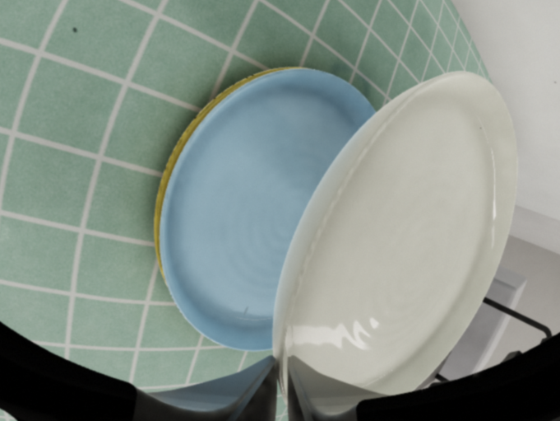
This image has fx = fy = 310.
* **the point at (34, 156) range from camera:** 11.6 cm
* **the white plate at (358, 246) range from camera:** 11.3 cm
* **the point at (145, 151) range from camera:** 15.1 cm
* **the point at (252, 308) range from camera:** 20.3 cm
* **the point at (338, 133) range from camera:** 20.9 cm
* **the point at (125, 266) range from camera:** 16.1 cm
